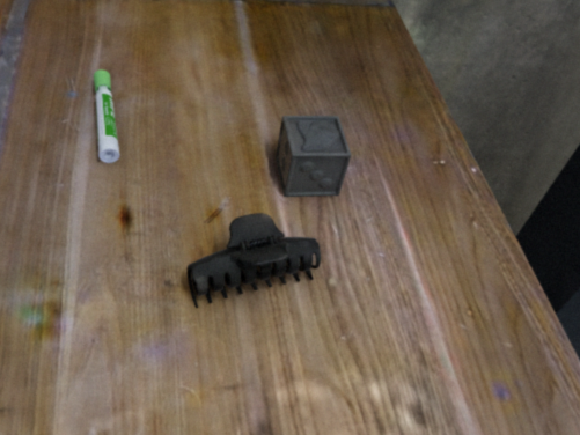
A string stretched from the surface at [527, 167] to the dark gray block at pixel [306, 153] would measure 113.2 cm.
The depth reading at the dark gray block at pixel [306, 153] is 50.2 cm.
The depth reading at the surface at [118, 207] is 50.1 cm.
